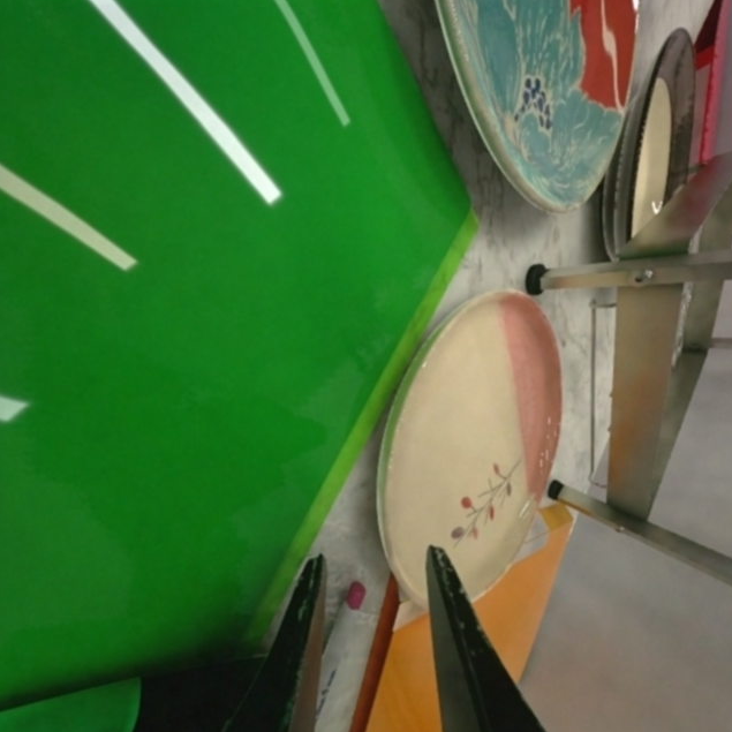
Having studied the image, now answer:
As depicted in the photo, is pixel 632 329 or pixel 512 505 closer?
pixel 632 329

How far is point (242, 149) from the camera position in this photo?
0.079 metres

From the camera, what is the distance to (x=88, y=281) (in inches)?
2.54

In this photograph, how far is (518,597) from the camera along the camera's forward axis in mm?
266

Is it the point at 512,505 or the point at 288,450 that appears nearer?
the point at 288,450

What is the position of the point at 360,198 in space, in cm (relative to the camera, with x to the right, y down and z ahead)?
(-0.3, -6.7, 10.5)

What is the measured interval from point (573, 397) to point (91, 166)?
408mm

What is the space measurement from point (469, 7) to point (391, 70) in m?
0.052

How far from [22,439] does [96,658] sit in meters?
0.075

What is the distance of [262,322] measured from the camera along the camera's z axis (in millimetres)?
91

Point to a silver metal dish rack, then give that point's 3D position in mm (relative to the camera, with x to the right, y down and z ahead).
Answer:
(643, 370), at (204, 4, 189)

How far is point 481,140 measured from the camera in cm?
14.8

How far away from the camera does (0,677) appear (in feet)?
0.222

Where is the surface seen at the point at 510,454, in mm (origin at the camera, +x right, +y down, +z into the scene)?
(114, 71, 204)

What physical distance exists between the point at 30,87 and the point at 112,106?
0.042ft

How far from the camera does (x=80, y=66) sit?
0.191ft

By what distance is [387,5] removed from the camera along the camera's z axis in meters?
0.105

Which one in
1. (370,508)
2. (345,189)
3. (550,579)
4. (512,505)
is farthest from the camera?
(550,579)
